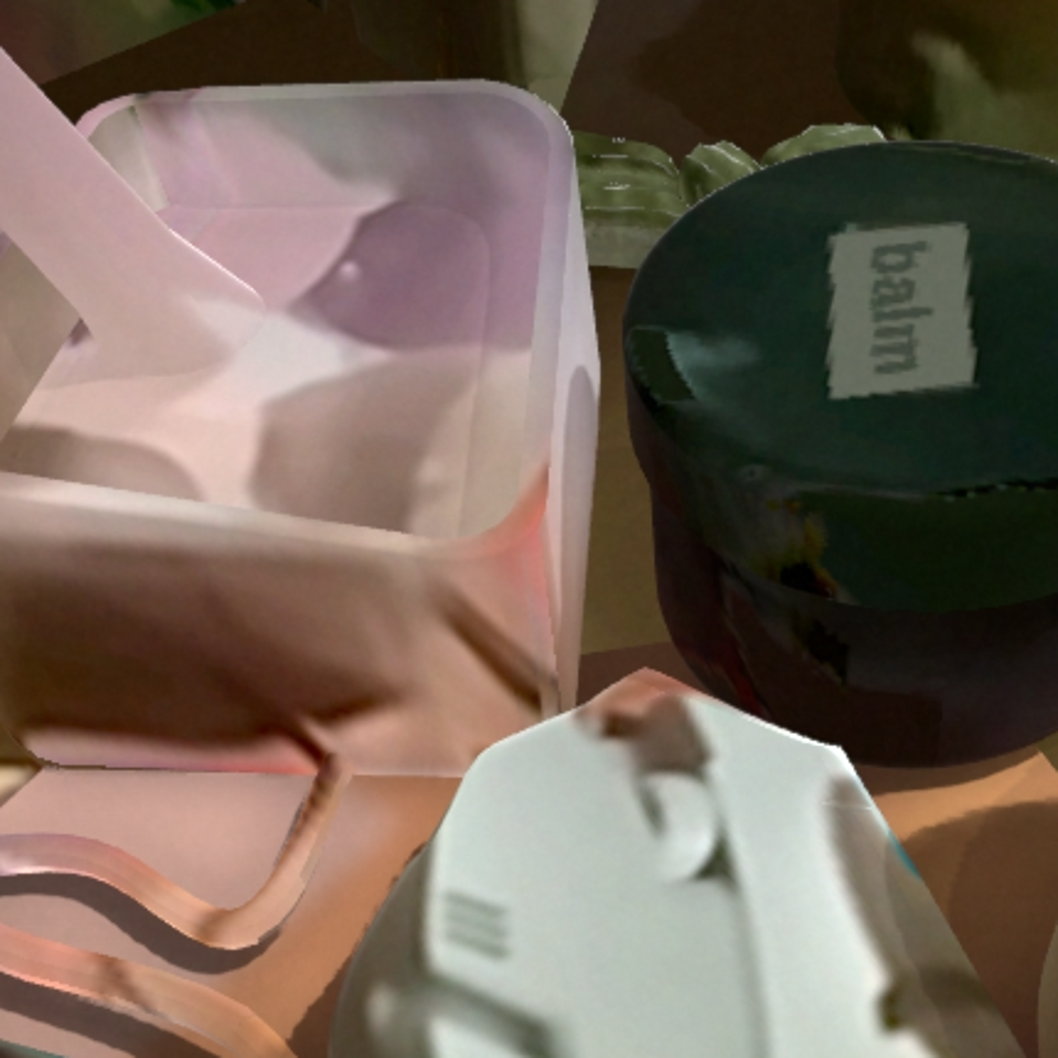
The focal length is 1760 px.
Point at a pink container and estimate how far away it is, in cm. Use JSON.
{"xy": [343, 549], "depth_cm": 22.7}
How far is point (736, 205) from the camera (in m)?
0.25
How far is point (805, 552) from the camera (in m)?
0.22
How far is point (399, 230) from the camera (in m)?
0.28
